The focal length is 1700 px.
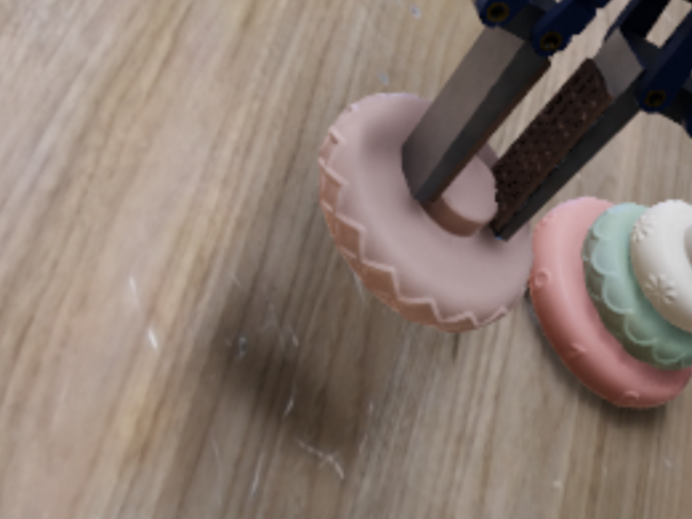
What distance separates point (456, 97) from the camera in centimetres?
47.5

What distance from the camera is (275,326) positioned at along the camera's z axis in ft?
1.821

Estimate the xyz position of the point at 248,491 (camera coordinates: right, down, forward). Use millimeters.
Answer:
(-30, 70, 519)

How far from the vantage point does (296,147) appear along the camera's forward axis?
59.7 cm

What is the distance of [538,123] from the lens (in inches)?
19.37

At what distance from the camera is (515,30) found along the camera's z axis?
1.473ft

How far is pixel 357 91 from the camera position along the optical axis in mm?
632

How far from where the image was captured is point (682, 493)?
2.172 feet

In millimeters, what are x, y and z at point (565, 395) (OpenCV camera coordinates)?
(81, 50, 640)

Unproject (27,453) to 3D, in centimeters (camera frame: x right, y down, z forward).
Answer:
(-8.9, 5.4, 47.2)

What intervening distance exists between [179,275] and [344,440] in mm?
77

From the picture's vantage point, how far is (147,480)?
496 mm

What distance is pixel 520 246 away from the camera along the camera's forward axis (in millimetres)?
509
